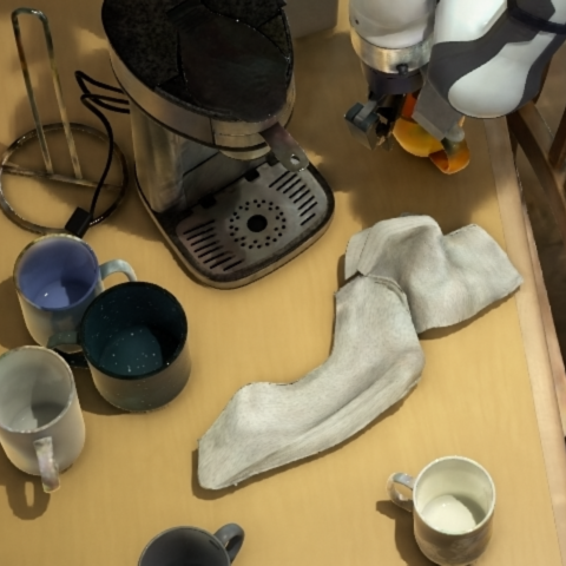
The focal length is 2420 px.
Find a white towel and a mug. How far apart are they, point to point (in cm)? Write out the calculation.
White towel: pixel (395, 272), depth ≈ 244.5 cm
Mug: pixel (65, 293), depth ≈ 246.0 cm
Gap across the image ≈ 33.6 cm
Depth gap = 246.0 - 244.5 = 1.5 cm
Straight-line distance = √(gap across the image² + depth gap²) = √(33.6² + 1.5²) = 33.6 cm
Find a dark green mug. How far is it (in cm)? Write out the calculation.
Pixel: (135, 376)
Edge pixels: (90, 304), (184, 387)
Size in pixels = √((184 - 90)² + (387 - 304)²) = 125 px
Real size ≈ 12.8 cm
Depth = focal length · real size / size in pixels = 2420 · 12.8 / 125 = 247.8 cm
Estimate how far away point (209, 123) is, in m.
2.211
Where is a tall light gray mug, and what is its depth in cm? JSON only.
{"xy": [19, 392], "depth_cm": 236.7}
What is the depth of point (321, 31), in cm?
259.4
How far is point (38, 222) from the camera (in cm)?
250.4
